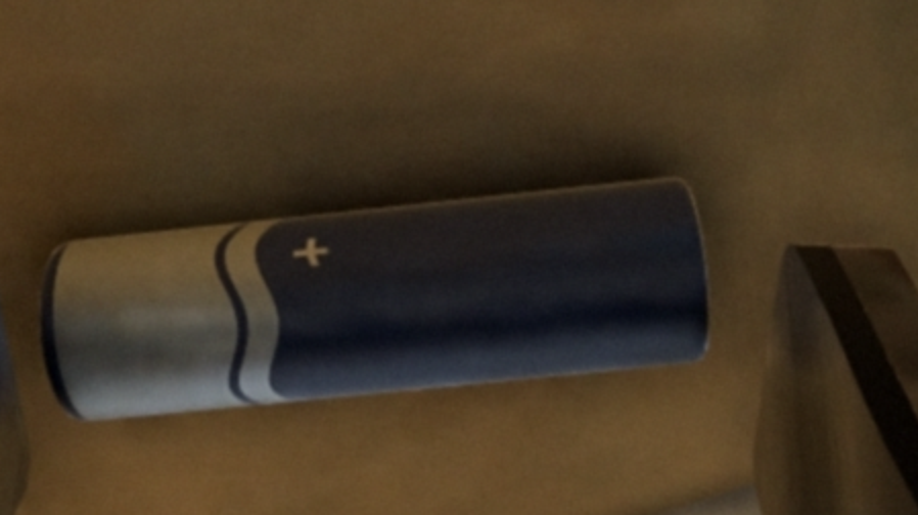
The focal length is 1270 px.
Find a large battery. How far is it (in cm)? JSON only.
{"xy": [266, 340], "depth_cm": 9.1}
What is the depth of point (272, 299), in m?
0.091
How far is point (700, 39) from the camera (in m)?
0.090
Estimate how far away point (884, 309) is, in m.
0.079
